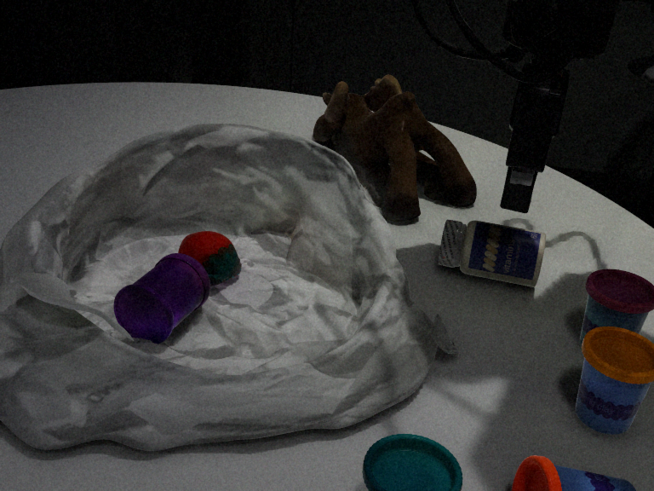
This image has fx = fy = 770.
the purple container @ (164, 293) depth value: 53.0 cm
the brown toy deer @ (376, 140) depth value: 79.4 cm
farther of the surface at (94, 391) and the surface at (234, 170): the surface at (234, 170)
